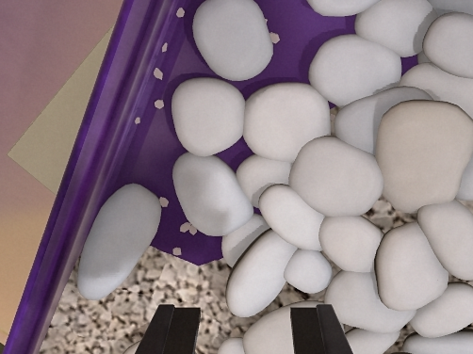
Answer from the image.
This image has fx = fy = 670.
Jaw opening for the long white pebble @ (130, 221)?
Somewhere near 2.1 cm.
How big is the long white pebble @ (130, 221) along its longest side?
4.8 cm end to end.
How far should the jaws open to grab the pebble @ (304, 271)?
roughly 1.7 cm
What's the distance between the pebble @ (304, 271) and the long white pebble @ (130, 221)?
Best guess: 6.7 cm.
